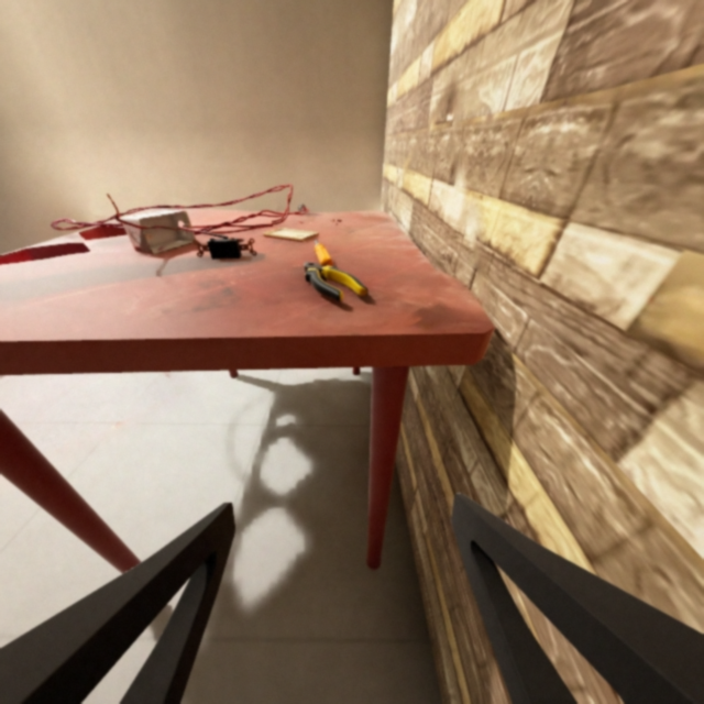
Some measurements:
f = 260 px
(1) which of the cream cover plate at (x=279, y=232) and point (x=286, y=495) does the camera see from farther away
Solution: Point (x=286, y=495)
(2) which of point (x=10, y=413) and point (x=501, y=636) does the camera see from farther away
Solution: Point (x=10, y=413)
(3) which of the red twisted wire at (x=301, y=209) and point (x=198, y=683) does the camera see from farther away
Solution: The red twisted wire at (x=301, y=209)
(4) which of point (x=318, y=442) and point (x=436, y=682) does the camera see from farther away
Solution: Point (x=318, y=442)
